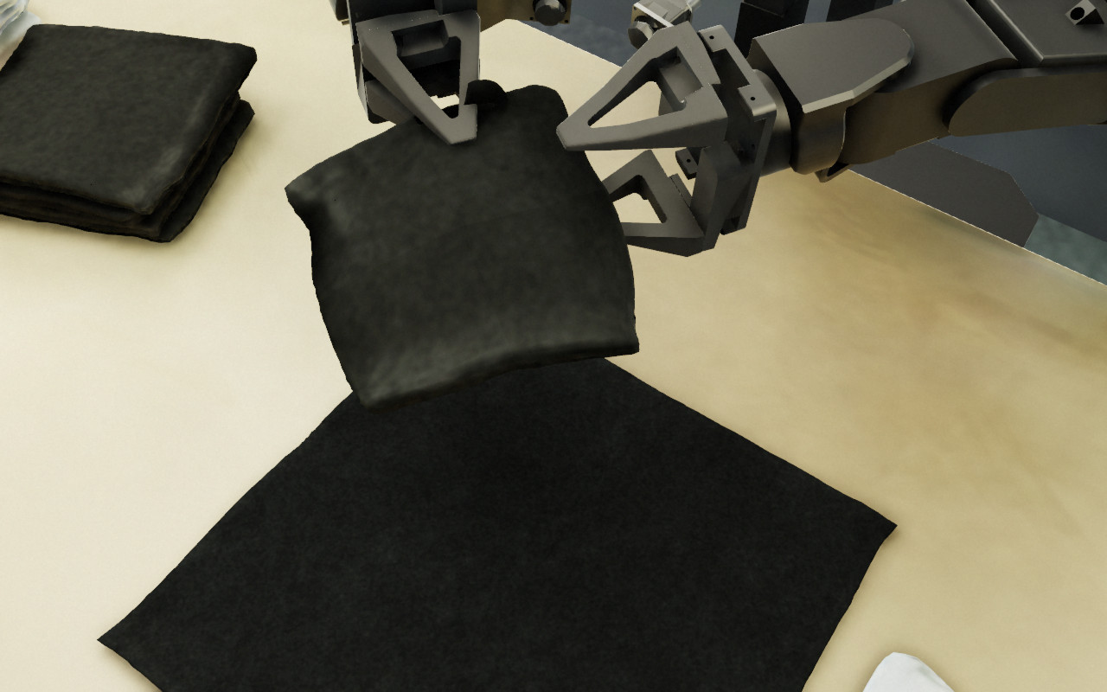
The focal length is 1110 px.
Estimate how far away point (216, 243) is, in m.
0.760
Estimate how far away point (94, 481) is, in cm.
64.1
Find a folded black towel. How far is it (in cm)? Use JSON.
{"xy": [547, 251], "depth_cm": 55.1}
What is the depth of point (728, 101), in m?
0.578
